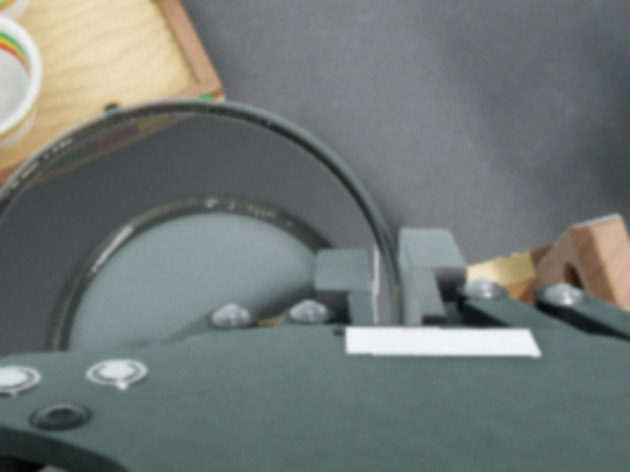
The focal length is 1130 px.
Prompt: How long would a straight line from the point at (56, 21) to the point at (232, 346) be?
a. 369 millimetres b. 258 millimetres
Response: b.

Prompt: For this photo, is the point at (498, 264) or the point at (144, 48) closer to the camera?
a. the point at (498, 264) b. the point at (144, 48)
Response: a.

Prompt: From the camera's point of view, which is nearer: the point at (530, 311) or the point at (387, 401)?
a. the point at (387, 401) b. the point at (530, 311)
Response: a.

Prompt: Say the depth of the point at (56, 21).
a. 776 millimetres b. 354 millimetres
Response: b.

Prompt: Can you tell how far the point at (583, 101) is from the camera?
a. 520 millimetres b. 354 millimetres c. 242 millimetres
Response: b.

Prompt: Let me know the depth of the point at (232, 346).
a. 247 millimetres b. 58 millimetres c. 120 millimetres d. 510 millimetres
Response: c.

